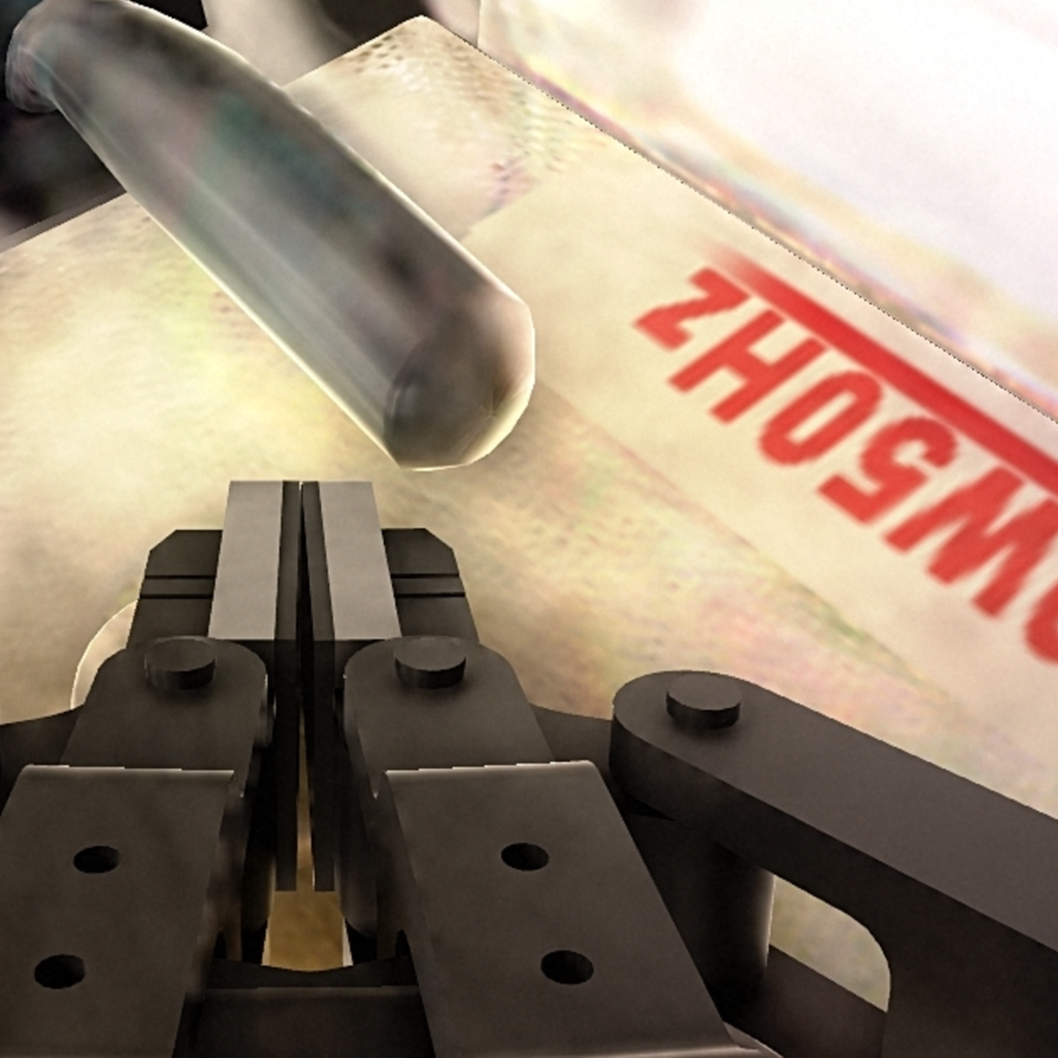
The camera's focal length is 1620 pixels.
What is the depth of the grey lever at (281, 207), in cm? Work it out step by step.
Physical span ≈ 2.0 cm
Edges: (214, 280), (344, 141)
Span in pixels = √((344 − 214)² + (280 − 141)²) = 190 px
Depth = focal length × physical span ÷ span in pixels = 1620 × 2.0 ÷ 190 = 17.1 cm
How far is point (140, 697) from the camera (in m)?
0.111
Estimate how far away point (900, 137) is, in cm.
19.8
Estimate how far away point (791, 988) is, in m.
0.112
